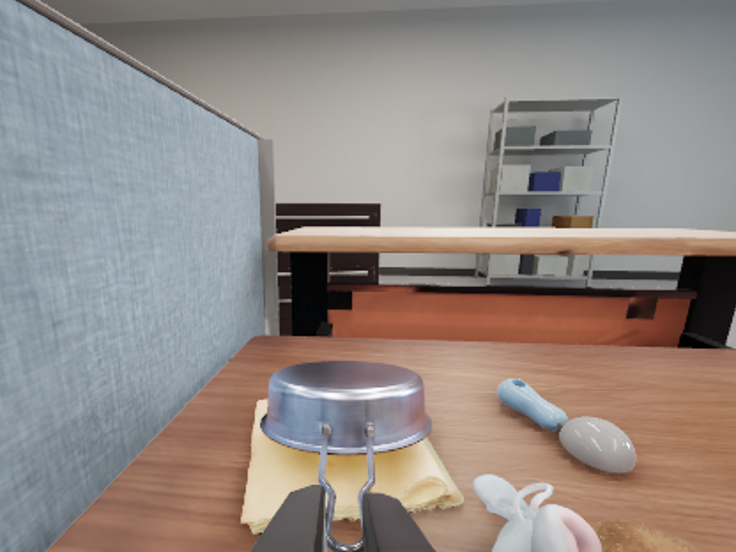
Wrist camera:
Input: Find the depth of the blue grey utensil near (618, 452). (Unit: inches) Use a full sentence.
Output: Looking through the camera, the blue grey utensil near (618, 452) is about 7.7 in away.
Input: whats closer to the camera the spot at (731, 501) or the spot at (338, 448)
Use a full sentence.
Output: Comparing how far the spot at (731, 501) and the spot at (338, 448) are from the camera, the nearer is the spot at (338, 448).
Input: So which is further, the spot at (726, 494) or the silver metal pan near (372, 406)? Use a full sentence.
Output: Of the spot at (726, 494) and the silver metal pan near (372, 406), the one sitting further away is the spot at (726, 494).
